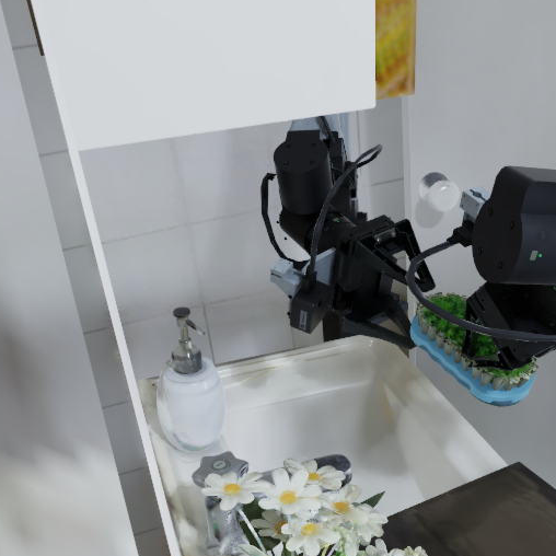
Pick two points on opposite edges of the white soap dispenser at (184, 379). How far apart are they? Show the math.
Actual size: about 6.5 cm
Opposite edges: (158, 379), (221, 379)
Size in pixels = 221 - 158 = 63 px
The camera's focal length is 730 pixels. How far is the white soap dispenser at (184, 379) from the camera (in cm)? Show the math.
Distance from the camera = focal length * actual size / size in pixels = 730 * 6.5 / 63 = 75.3 cm
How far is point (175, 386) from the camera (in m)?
0.751
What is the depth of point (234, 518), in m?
0.644
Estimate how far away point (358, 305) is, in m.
0.790
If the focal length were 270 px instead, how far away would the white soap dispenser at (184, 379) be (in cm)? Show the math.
Distance from the camera = focal length * actual size / size in pixels = 270 * 6.5 / 63 = 27.9 cm
